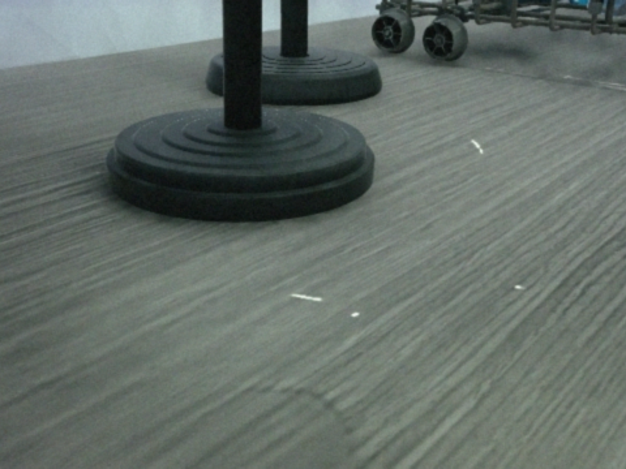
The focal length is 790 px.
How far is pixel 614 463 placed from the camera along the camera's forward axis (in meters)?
0.168

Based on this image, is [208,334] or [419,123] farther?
[419,123]

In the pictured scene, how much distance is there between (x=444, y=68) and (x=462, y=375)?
1.380ft

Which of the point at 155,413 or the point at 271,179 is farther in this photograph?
the point at 271,179

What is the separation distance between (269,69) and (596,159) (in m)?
0.198

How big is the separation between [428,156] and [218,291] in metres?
0.167

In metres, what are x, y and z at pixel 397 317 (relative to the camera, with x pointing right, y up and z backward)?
(0.025, -0.024, -0.228)

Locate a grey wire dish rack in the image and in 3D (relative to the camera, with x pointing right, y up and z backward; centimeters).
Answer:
(444, 33), at (9.9, 15.2, -58.8)

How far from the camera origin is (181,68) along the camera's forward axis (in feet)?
1.840

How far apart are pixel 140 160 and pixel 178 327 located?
0.333 feet

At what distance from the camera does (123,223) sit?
0.958 ft

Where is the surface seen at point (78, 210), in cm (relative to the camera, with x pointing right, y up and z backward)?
(-8.9, 0.9, -30.4)

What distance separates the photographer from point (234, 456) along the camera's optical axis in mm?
170

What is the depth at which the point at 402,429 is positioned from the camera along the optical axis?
0.179 m

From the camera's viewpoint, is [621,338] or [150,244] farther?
[150,244]

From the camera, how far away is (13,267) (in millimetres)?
256

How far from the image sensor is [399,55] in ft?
2.070

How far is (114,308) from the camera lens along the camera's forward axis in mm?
232
